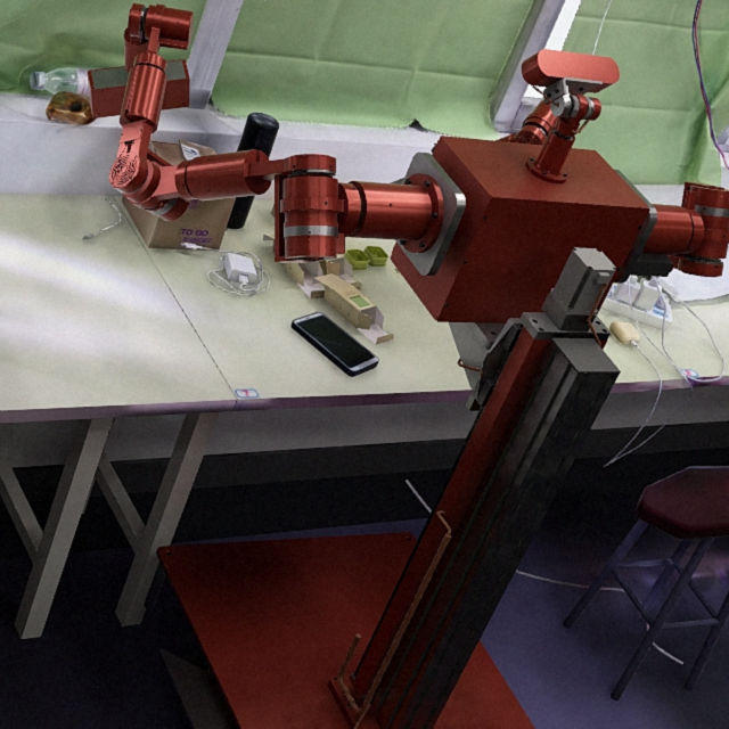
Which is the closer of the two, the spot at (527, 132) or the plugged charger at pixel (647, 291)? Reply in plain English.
That's the spot at (527, 132).

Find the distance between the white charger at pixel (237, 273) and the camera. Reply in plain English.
293 cm from the camera.

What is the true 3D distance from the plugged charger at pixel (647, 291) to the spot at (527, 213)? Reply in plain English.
They're about 92 cm apart.

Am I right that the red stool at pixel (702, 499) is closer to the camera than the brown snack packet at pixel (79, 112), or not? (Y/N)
N

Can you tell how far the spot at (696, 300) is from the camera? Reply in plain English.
Its depth is about 352 cm.

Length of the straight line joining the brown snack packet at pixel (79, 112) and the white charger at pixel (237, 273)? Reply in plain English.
Around 39 cm.

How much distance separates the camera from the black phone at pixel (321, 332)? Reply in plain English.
Around 288 cm.

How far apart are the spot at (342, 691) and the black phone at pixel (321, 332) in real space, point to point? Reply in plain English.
Looks like 63 cm.

